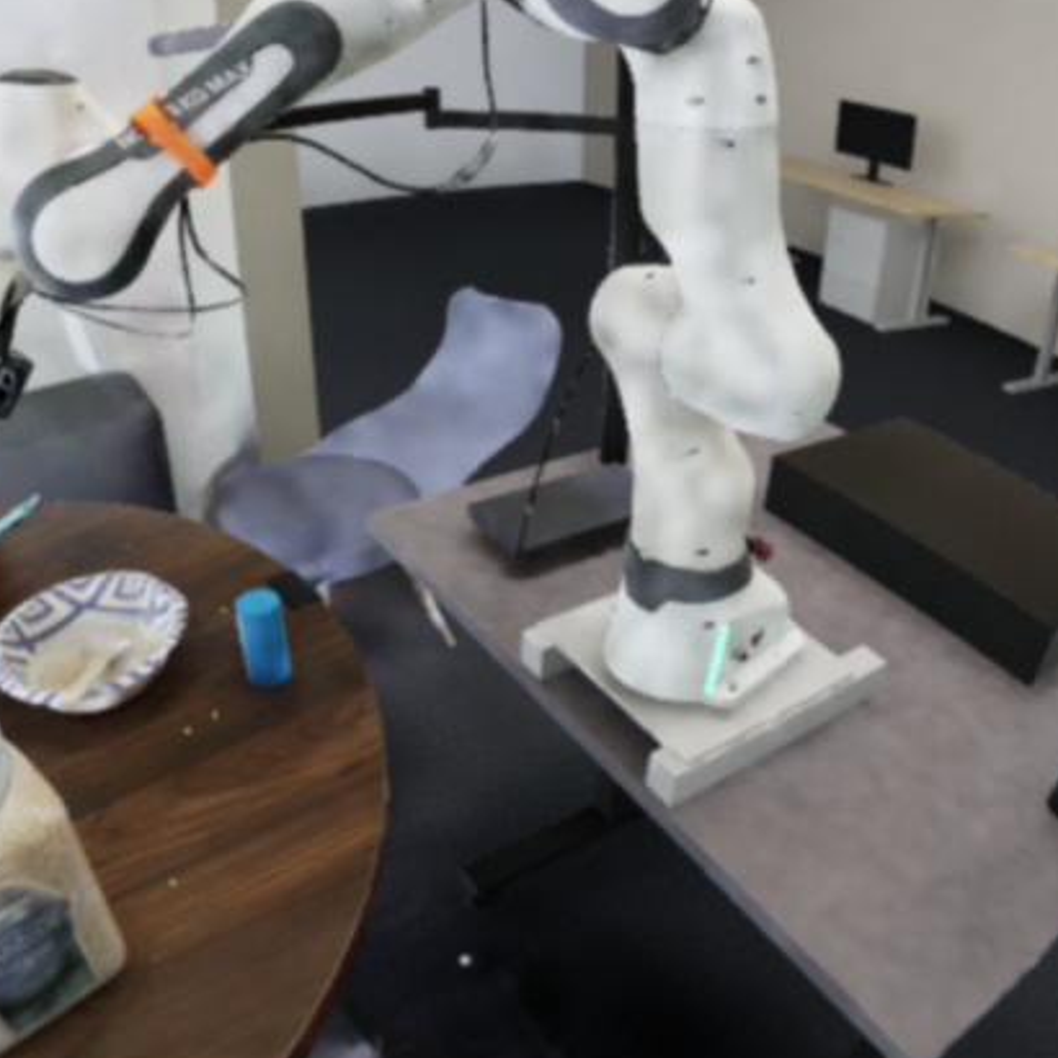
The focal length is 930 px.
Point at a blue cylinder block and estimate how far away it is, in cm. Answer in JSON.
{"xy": [264, 654], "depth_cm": 60.2}
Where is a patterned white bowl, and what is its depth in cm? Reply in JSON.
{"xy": [42, 646], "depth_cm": 64.8}
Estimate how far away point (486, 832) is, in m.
1.906
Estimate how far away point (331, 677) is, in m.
0.626
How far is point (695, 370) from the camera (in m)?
0.690
